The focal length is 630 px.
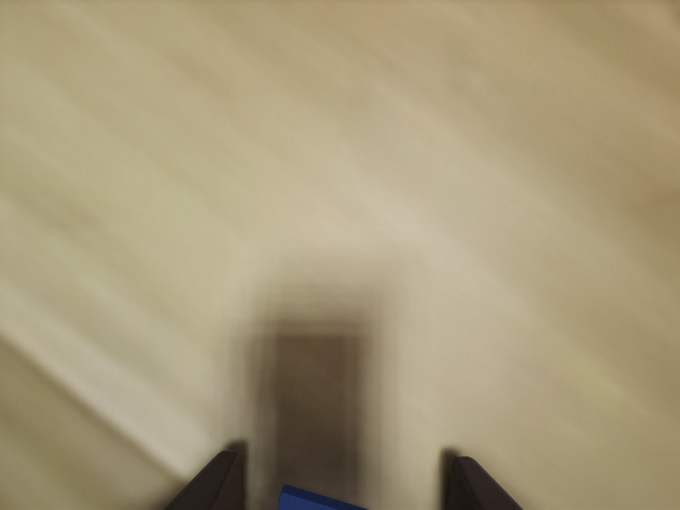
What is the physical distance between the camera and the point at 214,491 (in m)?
0.087

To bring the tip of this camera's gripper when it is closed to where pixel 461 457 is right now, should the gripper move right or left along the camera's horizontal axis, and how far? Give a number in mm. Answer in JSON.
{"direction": "right", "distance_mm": 19}

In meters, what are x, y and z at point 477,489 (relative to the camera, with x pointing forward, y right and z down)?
(0.089, 0.020, 0.033)

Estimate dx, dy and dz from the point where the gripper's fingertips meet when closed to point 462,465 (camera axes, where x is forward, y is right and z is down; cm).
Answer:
(-0.8, 1.8, -0.6)

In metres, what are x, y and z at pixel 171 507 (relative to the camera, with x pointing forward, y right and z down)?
(0.082, -0.022, 0.033)

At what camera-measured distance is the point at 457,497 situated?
9.9cm

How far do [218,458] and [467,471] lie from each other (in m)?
0.038

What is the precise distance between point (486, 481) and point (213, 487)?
39 millimetres

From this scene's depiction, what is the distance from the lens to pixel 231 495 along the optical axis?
0.318 feet

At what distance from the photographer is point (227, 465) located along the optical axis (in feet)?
0.314

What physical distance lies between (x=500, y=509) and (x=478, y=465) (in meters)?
0.015

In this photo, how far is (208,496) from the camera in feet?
0.279

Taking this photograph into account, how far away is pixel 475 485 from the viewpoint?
0.091 metres

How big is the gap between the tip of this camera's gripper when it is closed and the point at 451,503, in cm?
1.8

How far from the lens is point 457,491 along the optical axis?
0.099m

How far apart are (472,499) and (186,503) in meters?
0.039

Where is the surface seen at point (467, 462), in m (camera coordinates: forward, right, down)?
(0.099, 0.020, 0.033)

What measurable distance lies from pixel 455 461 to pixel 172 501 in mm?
45

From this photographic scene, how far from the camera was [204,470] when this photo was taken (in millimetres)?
94

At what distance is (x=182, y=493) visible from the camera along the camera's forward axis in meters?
0.086
